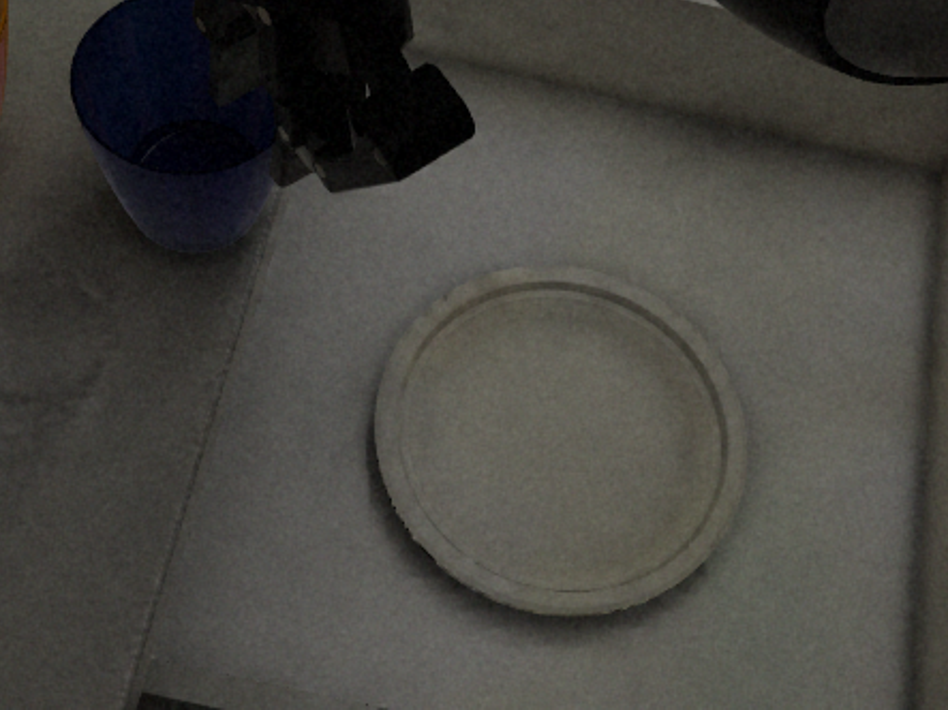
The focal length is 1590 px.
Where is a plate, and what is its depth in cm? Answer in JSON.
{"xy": [617, 452], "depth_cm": 76.3}
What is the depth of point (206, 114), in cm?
61.0
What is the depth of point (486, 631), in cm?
71.4
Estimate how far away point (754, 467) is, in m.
0.771
